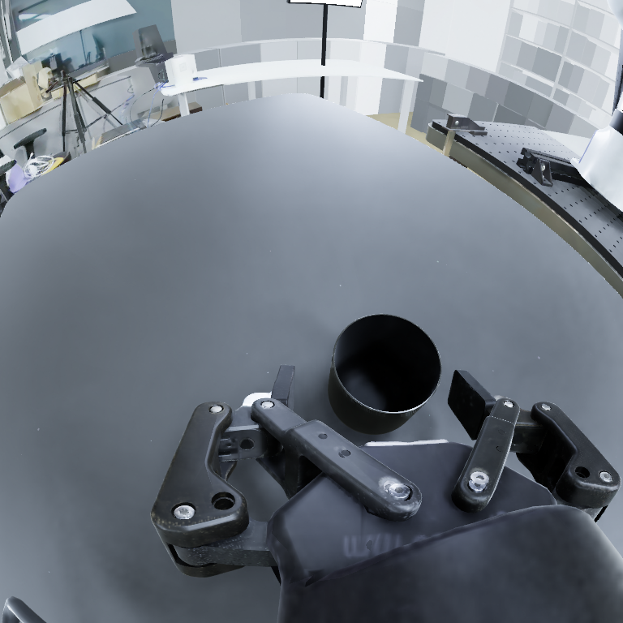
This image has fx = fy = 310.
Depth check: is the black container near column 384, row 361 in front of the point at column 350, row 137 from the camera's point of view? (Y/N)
Y

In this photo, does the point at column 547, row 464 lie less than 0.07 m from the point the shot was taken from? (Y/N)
N

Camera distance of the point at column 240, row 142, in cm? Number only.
40.2

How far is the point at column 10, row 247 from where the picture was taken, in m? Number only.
0.273

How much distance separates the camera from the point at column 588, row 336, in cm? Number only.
20.9

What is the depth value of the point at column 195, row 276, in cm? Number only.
23.8

